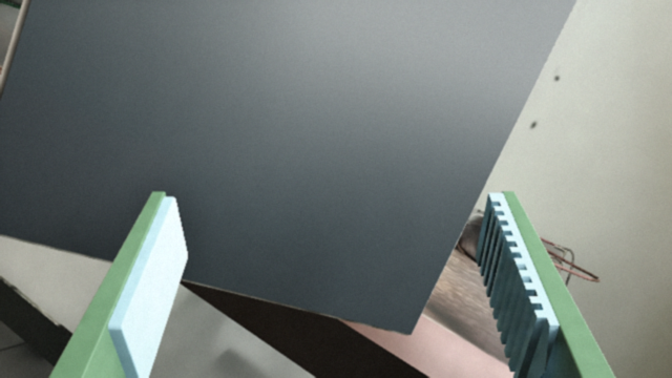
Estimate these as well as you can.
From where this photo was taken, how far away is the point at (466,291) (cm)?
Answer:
34.0 centimetres
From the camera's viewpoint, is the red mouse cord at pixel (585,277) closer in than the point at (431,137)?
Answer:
No
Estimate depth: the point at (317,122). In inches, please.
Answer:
7.3 inches
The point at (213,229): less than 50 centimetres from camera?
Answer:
Yes
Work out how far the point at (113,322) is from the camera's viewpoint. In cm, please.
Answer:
11.1 centimetres
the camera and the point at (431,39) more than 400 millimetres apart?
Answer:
No
